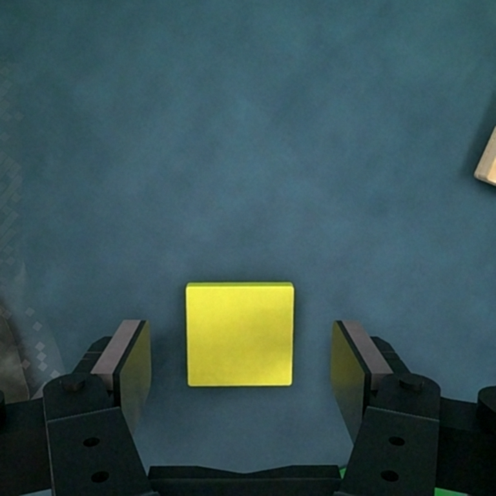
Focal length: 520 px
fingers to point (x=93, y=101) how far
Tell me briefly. Distance from the fingertips to point (x=93, y=101): 9.0 cm.
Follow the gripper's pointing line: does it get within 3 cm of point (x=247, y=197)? no
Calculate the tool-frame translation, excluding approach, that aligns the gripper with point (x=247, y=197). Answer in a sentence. The alignment correction needed for point (x=247, y=197) in the end effector's frame is 0.2 cm to the right and 4.2 cm up.
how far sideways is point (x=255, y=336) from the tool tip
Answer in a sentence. The lateral shift required before the jaws line up with point (x=255, y=336) is 0.5 cm to the right.
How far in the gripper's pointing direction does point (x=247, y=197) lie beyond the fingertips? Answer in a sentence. Ignoring sideways offset, point (x=247, y=197) is ahead of the fingertips along the approach axis by 2.7 cm.
